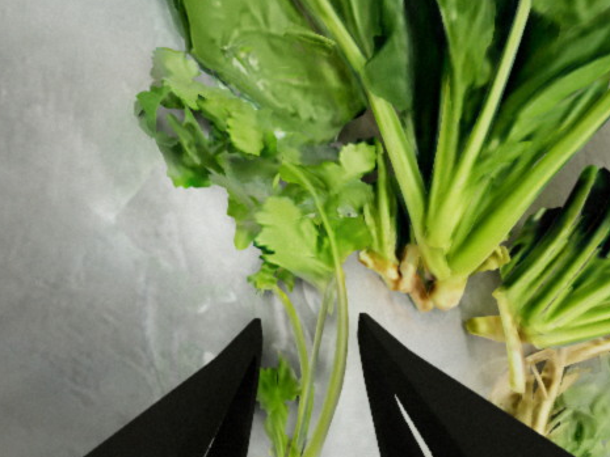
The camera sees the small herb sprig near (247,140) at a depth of 4.0 inches.
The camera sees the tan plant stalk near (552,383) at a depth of 5.9 inches.
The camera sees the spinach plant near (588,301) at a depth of 4.7 inches.
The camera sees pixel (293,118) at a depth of 5.3 inches.
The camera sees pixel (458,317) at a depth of 5.9 inches.
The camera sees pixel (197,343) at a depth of 4.4 inches.
